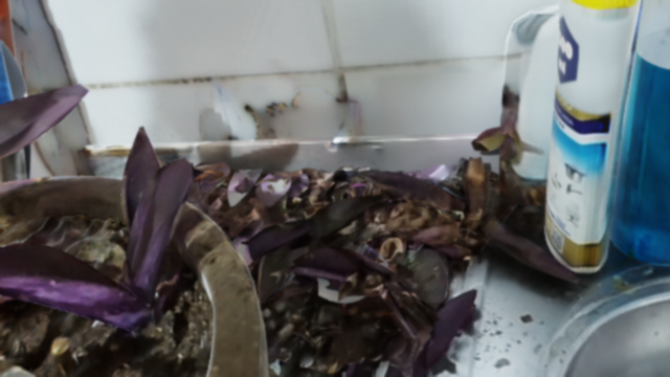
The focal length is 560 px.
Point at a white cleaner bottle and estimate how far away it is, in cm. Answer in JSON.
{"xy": [598, 47], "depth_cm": 28.1}
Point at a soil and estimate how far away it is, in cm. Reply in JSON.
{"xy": [188, 315], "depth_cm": 22.1}
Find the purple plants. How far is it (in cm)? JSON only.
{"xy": [93, 297], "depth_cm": 18.4}
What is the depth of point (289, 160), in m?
0.482
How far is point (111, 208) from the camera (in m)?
0.263
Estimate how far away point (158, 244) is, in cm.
18.7
